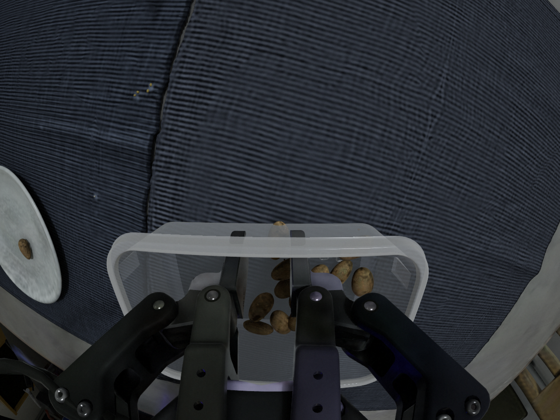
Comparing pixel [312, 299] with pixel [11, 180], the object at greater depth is pixel [11, 180].
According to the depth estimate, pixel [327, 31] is 11 cm from the camera.
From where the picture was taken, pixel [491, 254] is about 15 cm away.
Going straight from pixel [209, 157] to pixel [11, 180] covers 18 cm.
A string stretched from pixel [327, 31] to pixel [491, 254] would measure 19 cm.
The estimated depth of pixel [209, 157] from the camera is 13 cm.
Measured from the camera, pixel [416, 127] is 12 cm away.
